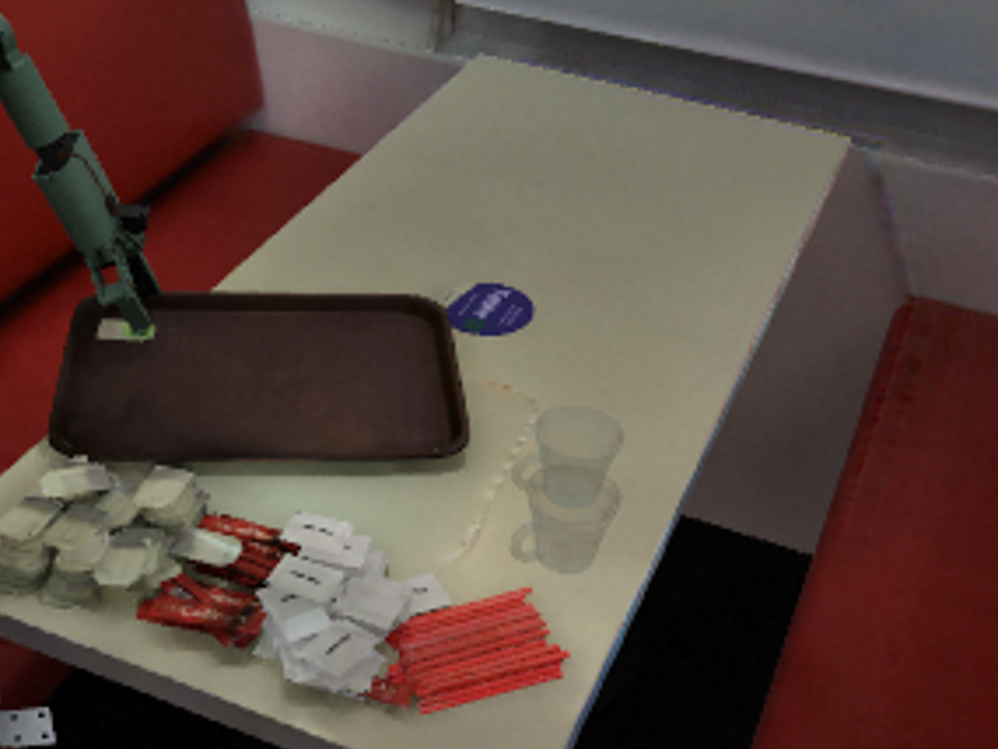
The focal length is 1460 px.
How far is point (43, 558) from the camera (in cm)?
127.9
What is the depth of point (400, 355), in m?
1.61
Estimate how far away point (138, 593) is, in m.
1.28
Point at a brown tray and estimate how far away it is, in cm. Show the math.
Location: (313, 365)
Endpoints: (60, 376), (461, 376)
Apparent size = 461 − 60 = 401 px
True size ≈ 41.9 cm
Distance from the camera = focal length × true size / apparent size = 1460 × 41.9 / 401 = 152.6 cm
